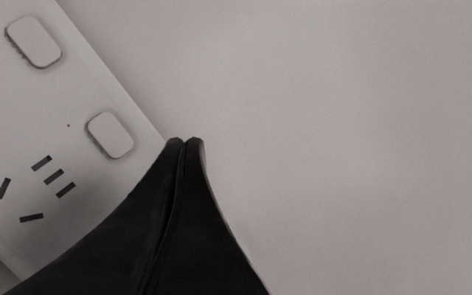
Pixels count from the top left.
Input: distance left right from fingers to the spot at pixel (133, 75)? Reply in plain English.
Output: To line the gripper up with the spot at pixel (133, 75), it needs to move 0.035 meters left.
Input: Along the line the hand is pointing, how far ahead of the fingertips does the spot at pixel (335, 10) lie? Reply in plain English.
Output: The forward offset of the spot at pixel (335, 10) from the gripper's fingertips along the gripper's axis is 0.144 meters.
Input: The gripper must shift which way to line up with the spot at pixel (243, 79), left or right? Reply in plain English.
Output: To center on the spot at pixel (243, 79), the arm must translate right.
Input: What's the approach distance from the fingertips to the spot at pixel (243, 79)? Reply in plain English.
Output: The axial distance from the jaws to the spot at pixel (243, 79) is 0.090 meters.
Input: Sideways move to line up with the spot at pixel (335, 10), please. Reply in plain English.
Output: The lateral offset of the spot at pixel (335, 10) from the gripper fingertips is 0.077 meters right.
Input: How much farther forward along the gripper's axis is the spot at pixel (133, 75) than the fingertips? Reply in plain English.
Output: Along the gripper's pointing direction, the spot at pixel (133, 75) lies ahead of the fingertips by 0.068 meters.
